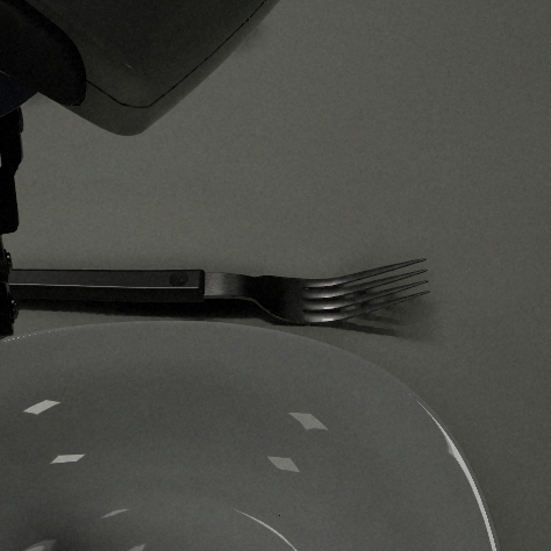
The actual distance between point [147, 173] and the cutlery at pixel [28, 283] is close to 0.078 m.
From the viewpoint of this photo, the cutlery at pixel [28, 283] is 0.532 m away.
distance from point [526, 376] to point [219, 327] is roughly 0.121 m
The distance of point [294, 284] from point [458, 100] is about 0.128 m.
Point [342, 142] and point [162, 515] sit about 0.193 m from each other.
In camera coordinates, point [219, 327] has a depth of 0.486 m.
In camera coordinates, point [458, 100] has a depth of 0.621 m.
